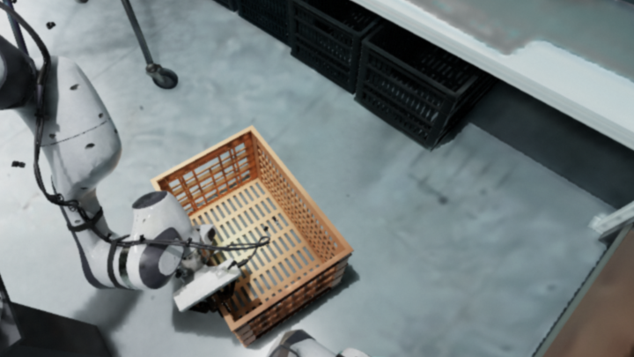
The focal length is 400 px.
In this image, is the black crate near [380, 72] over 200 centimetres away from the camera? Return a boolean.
False

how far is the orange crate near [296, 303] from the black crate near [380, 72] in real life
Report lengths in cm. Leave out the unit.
76.6

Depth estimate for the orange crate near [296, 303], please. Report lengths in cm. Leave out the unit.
107.8

